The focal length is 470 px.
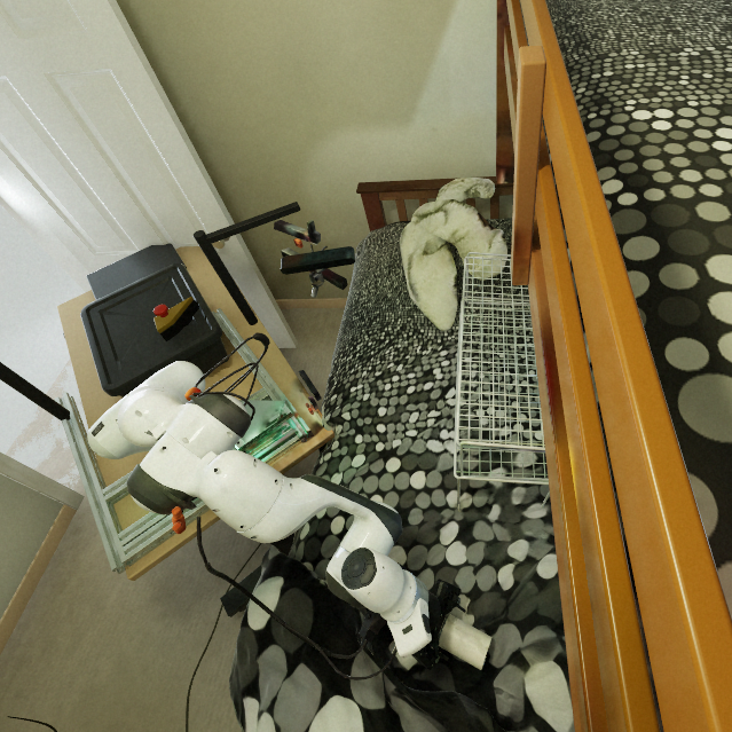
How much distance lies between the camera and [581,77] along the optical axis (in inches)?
28.58

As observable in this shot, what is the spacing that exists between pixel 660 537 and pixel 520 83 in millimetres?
514

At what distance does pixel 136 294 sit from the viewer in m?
1.732

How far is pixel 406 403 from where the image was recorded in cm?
143.2

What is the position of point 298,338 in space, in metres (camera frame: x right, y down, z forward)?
(-0.349, -0.179, 2.732)

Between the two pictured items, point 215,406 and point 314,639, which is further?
point 314,639

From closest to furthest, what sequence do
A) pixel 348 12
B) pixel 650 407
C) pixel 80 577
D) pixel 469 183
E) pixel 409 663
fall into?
1. pixel 650 407
2. pixel 409 663
3. pixel 348 12
4. pixel 469 183
5. pixel 80 577

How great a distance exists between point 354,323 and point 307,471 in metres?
0.863

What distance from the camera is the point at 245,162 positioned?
6.734 feet

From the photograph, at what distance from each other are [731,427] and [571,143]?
283 mm

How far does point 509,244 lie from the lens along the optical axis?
173.1 centimetres

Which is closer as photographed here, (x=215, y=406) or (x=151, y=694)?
(x=215, y=406)

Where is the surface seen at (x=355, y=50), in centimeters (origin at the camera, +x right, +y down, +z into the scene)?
(-3.4, -112.8, 155.9)

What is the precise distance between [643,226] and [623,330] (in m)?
0.330

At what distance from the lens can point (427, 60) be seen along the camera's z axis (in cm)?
153.3

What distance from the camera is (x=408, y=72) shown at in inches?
62.39

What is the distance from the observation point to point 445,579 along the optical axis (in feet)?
3.819
